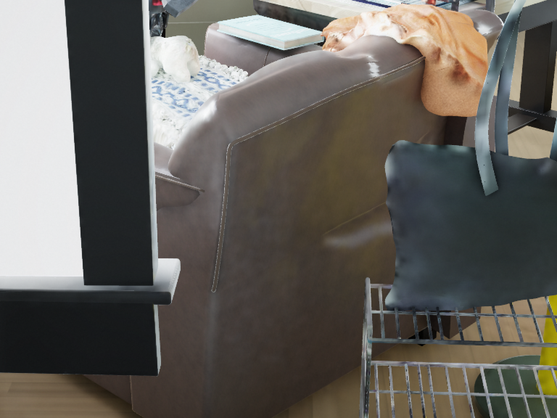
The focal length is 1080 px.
- Straight-line distance, the wire basket near (x=367, y=377) to the dark tote bag near (x=487, y=243)? Tell me briefly.
- It comes to 34 cm.
- whether the surface at (x=197, y=105) is farther from the viewer than the dark tote bag near (x=487, y=243)
Yes or no?
- yes
- Out of the plush toy near (x=169, y=51) and the wire basket near (x=367, y=377), which one is the farther away? Tell me briefly.
- The plush toy is the more distant one.
- Compare the depth of the surface at (x=291, y=292) and the surface at (x=157, y=37); which is closer to the camera? Tell me briefly.
- I'd say the surface at (x=291, y=292).
- How far from the camera would you say the orange blanket near (x=460, y=46) is? Tell me briefly.
- 220 cm, roughly.
- Let me know whether the surface at (x=269, y=326) is farther from the camera than 500 cm. Yes or no?
- no
- What's the depth to the surface at (x=421, y=347)? Tell me briefly.
- Around 269 cm.
- Farther one, the surface at (x=72, y=308) or the surface at (x=344, y=397)? Tell me briefly.
- The surface at (x=344, y=397) is deeper.
